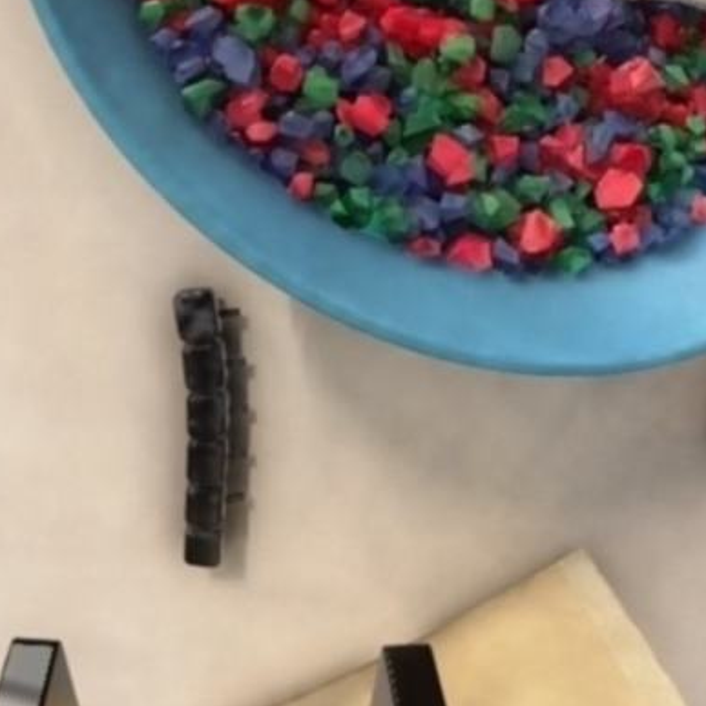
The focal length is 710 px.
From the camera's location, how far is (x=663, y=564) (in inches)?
8.36

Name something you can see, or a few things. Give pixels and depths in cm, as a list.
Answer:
- black segmented strip (212, 380): 16.5 cm

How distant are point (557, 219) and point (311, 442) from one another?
3.46 inches

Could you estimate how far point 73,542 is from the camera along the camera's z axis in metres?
0.185

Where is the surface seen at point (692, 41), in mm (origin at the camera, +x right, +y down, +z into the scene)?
(70, -62, 124)

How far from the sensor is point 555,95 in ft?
0.426

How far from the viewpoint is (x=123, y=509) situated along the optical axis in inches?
7.22

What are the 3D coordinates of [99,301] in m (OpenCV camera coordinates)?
(-0.062, -0.013, 0.166)

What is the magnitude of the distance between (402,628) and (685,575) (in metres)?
0.098

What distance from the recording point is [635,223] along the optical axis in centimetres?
13.3

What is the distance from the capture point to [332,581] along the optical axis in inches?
7.79

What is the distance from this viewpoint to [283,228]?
11.2cm

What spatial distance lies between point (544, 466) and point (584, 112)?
10.1 centimetres

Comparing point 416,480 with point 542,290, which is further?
point 416,480

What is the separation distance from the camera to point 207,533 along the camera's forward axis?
0.580 ft

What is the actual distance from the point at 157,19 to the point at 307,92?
28 millimetres

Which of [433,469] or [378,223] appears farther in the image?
[433,469]
